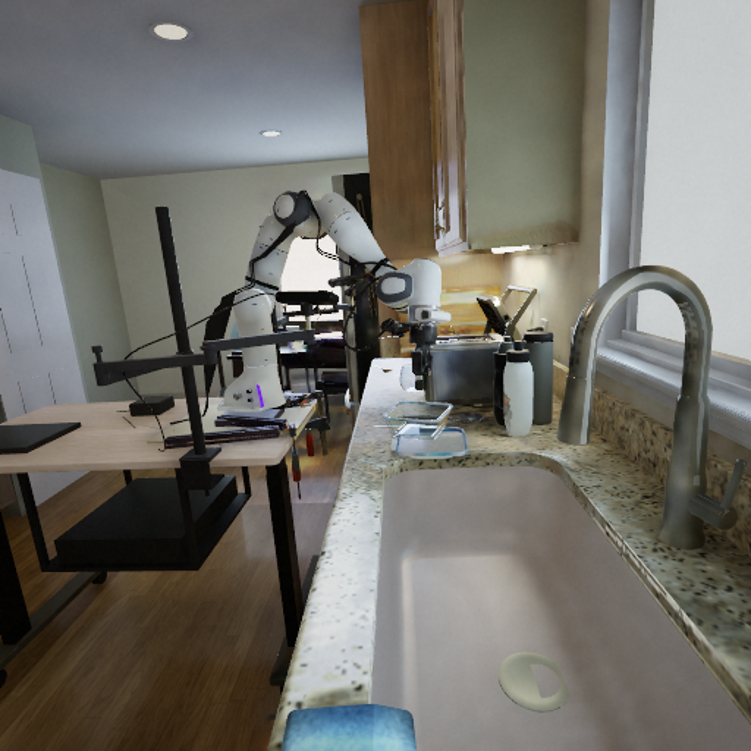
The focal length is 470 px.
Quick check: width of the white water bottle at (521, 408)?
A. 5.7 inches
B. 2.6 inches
B.
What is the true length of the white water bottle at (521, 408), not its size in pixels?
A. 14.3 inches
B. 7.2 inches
B.
